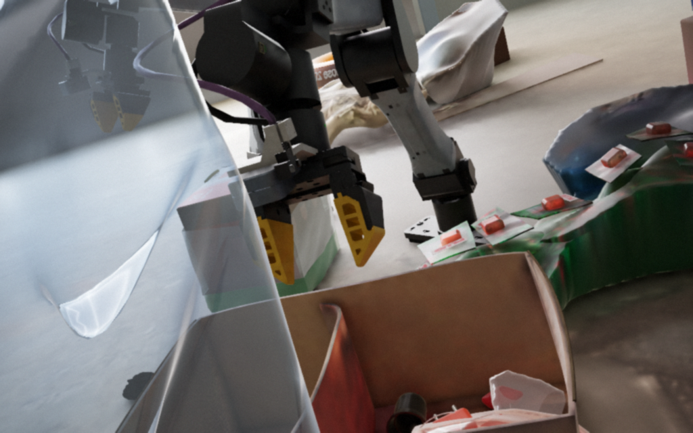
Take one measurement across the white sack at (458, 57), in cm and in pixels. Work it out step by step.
True size ≈ 26.0 cm
Opposite edges: (422, 86), (503, 23)
Apparent size = √((503 − 422)² + (86 − 23)²) = 103 px
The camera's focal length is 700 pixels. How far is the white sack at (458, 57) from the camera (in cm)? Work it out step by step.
Depth = focal length × true size / apparent size = 700 × 26.0 / 103 = 176.7 cm
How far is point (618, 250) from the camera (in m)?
0.843
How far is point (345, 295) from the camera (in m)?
0.741
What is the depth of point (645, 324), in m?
0.782
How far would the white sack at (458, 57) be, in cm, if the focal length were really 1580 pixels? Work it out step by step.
Depth = focal length × true size / apparent size = 1580 × 26.0 / 103 = 398.8 cm
